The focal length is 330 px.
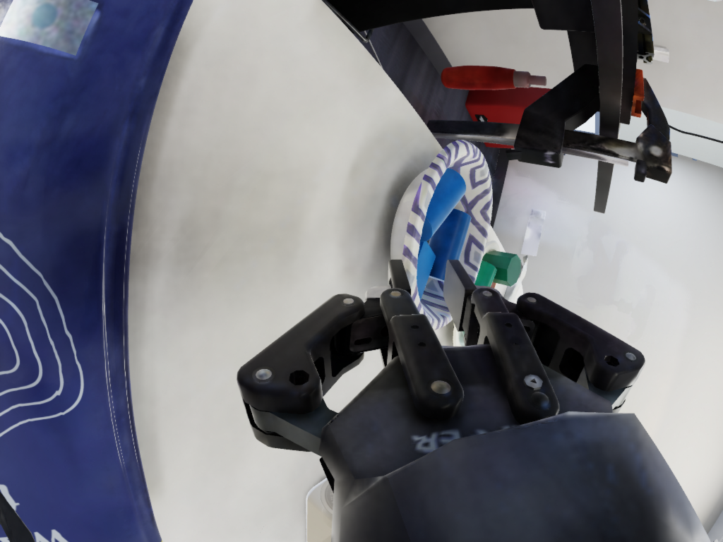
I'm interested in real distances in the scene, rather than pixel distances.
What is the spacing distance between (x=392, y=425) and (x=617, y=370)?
7.3 cm

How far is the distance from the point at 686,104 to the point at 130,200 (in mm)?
1830

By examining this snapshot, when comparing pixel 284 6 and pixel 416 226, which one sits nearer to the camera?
pixel 284 6

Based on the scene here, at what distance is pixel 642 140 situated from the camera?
0.168m

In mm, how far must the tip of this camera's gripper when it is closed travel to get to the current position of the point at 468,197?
148

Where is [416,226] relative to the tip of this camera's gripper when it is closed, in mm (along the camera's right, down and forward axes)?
(0, -29, 18)

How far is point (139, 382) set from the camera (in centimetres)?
12.0

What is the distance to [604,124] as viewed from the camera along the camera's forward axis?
179mm

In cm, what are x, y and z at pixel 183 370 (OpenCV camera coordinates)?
(-8.5, 4.7, 13.7)

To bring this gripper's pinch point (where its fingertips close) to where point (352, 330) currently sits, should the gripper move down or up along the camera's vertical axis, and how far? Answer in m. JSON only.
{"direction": "down", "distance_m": 0.020}

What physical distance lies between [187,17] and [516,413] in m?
0.175

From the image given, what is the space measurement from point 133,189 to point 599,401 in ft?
0.459

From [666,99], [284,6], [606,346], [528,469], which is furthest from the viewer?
[666,99]

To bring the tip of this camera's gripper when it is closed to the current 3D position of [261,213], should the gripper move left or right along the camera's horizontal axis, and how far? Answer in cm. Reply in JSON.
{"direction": "left", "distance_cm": 8.0}

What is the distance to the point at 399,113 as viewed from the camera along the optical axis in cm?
21.2

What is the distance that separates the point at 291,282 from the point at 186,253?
6.4 centimetres

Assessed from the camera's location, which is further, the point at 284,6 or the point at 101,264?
the point at 284,6

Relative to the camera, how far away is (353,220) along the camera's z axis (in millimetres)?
205

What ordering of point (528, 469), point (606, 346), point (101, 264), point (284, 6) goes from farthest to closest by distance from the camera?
point (284, 6)
point (606, 346)
point (101, 264)
point (528, 469)

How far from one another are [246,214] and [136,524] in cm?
14.7

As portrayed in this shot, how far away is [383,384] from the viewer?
0.280 feet

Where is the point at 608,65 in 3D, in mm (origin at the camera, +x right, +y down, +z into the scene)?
(140, -116, 125)

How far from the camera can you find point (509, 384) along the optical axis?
0.078 metres

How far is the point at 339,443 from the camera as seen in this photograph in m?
0.067

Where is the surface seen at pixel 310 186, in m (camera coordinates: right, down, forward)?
(-0.027, -0.045, 0.171)

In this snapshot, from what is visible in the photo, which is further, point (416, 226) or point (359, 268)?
point (359, 268)

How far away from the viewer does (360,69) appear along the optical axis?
0.567ft
